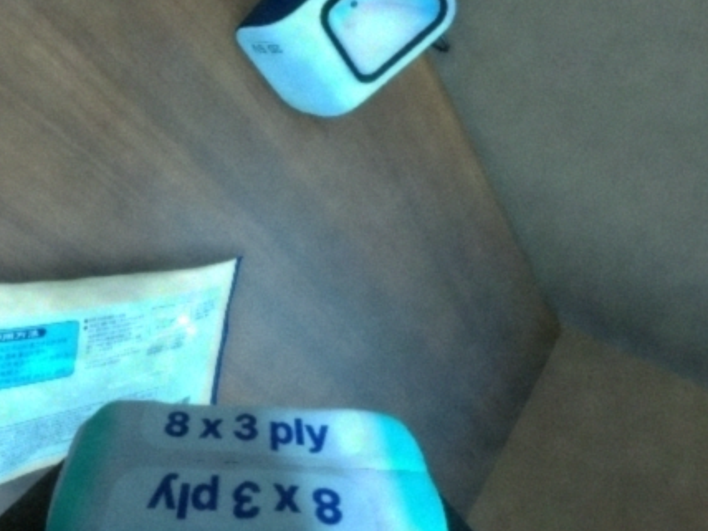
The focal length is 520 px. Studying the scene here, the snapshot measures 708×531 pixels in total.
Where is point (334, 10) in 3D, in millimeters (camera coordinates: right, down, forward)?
(-17, -178, 336)

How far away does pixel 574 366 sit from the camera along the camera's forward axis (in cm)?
98.9

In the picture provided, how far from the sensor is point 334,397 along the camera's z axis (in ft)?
1.894

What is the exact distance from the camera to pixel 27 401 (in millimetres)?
284

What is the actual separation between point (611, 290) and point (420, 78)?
42.3cm

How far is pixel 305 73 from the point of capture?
0.326 meters

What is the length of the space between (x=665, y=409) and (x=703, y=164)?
0.546 metres

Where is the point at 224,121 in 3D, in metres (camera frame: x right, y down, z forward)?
(-0.097, -0.104, 0.347)

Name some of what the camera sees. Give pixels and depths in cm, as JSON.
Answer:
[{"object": "barcode scanner", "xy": [326, 60], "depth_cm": 32.1}]

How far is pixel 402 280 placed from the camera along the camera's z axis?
1.959 ft

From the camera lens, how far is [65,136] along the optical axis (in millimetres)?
267

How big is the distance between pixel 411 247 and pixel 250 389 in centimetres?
22.3

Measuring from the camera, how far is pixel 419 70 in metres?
0.492

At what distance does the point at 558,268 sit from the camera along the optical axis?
817 millimetres
